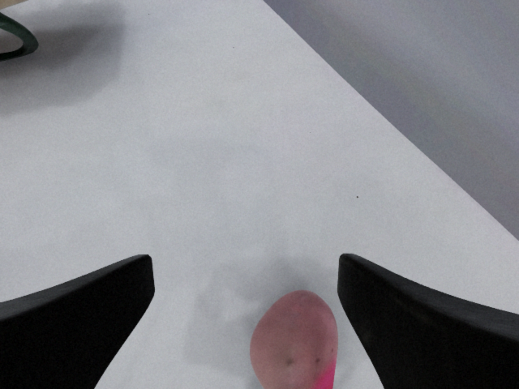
Would the gripper have to move left or right to meet pixel (306, 361)?
right
What's the distance to the peach from the camera position?
12.0 cm
What left-right and up-down translation of the end effector aligns it with the beige bag seen at (22, 34), leaving depth alone?
27.1 cm left and 19.6 cm up
Before grasping the peach, does the gripper need to go left? (yes/no)
no
How much should the end effector move right or left, up or down, and forward or back to get to pixel (332, 331)?
5.3 cm right, 5.5 cm down and 2.5 cm forward
aligned with pixel (281, 322) within 3.9 cm? (yes/no)
no
